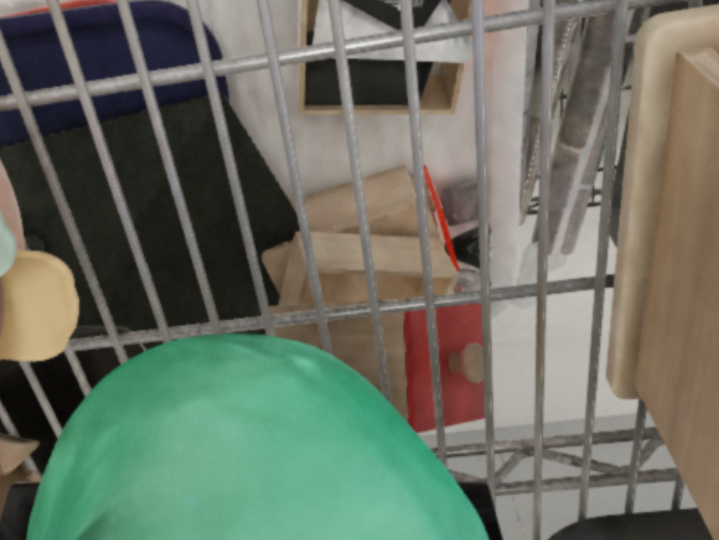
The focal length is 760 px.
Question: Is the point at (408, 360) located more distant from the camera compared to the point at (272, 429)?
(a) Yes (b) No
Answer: (a)

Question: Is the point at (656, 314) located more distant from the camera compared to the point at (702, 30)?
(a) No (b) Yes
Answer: (b)

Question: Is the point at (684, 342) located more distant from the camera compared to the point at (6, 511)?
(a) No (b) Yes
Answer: (b)

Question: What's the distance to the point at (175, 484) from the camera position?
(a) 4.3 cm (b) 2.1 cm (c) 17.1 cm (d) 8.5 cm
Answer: (d)

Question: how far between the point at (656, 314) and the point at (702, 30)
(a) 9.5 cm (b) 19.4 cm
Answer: (a)

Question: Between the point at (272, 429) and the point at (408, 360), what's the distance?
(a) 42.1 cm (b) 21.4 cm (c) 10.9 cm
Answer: (a)

